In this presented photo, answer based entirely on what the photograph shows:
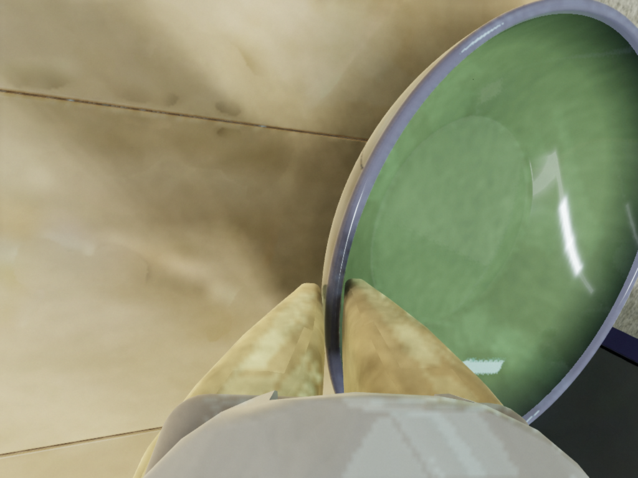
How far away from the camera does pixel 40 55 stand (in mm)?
202

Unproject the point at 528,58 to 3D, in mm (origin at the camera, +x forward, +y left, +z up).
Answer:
(246, -90, 77)

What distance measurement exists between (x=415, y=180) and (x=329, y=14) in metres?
0.08

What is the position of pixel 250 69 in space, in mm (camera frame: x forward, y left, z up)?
(245, 29, 72)

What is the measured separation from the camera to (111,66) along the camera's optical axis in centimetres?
21.6

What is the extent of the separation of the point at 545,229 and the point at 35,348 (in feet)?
0.85

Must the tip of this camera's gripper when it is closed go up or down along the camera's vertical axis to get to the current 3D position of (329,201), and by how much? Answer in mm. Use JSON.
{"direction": "up", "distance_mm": 35}

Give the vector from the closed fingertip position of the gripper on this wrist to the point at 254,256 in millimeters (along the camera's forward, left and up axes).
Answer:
(58, 36, 8)

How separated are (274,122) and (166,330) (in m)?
0.11

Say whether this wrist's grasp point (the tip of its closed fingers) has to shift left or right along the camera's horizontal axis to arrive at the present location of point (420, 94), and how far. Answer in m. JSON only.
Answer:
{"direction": "right", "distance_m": 0.028}

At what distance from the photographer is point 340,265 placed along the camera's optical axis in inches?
7.44

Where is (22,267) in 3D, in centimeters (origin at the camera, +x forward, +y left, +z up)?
(22.2, 11.5, -1.1)

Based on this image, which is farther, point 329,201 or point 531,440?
point 329,201

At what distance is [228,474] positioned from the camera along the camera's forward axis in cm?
6.9

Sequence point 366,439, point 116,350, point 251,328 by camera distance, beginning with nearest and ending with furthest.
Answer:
1. point 366,439
2. point 251,328
3. point 116,350

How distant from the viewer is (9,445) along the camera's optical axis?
24.3 centimetres

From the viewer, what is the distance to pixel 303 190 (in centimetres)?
27.9

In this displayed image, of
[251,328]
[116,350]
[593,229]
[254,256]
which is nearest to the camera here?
[251,328]

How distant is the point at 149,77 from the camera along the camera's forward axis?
0.22m

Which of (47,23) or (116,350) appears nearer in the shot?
(47,23)

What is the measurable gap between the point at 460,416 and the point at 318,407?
1.9 centimetres

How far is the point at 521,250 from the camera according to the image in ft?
1.04

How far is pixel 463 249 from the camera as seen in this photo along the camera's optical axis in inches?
11.48

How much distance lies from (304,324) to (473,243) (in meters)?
0.16

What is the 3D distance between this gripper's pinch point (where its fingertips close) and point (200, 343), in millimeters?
92

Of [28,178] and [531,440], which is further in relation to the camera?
[28,178]
